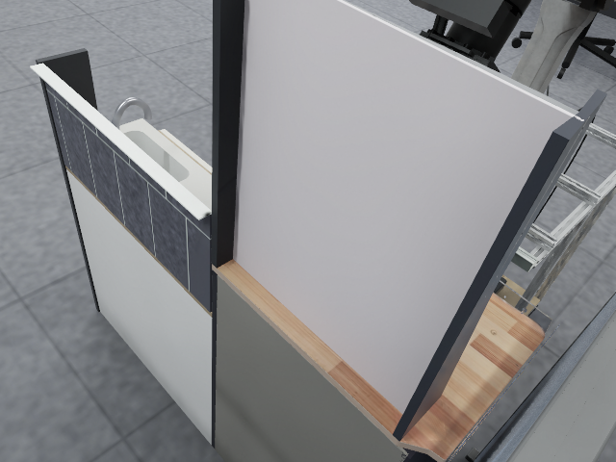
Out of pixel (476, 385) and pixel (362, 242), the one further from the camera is pixel (476, 385).
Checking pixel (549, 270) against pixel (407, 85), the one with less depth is pixel (407, 85).
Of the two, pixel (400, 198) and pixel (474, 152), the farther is pixel (400, 198).
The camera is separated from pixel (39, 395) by 1.191 m.
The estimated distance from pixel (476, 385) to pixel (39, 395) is 0.997 m.
